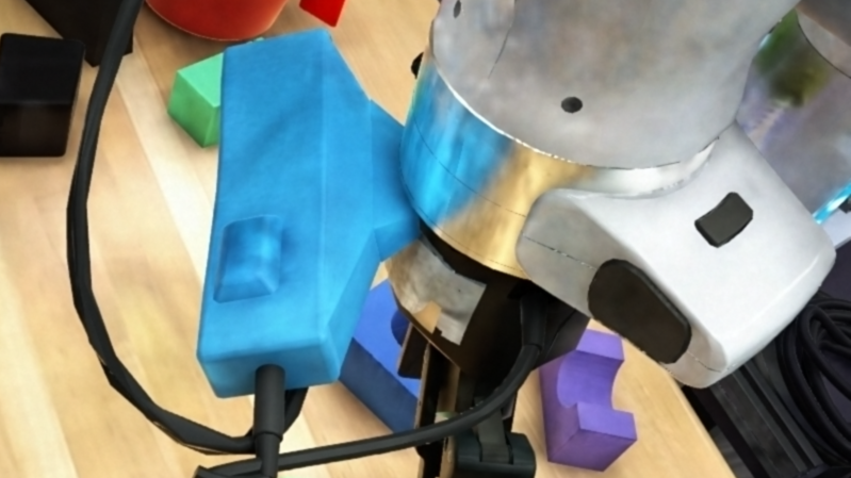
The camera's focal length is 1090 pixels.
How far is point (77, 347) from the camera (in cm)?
59.0
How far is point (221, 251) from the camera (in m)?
0.31
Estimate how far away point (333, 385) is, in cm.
62.7
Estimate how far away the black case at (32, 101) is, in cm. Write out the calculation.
Physical size ≈ 7.3 cm
Opposite edges: (24, 157), (43, 36)
Size in pixels = √((43 - 24)² + (157 - 36)²) = 122 px
Depth = focal length · physical size / size in pixels = 1090 · 7.3 / 122 = 65.2 cm
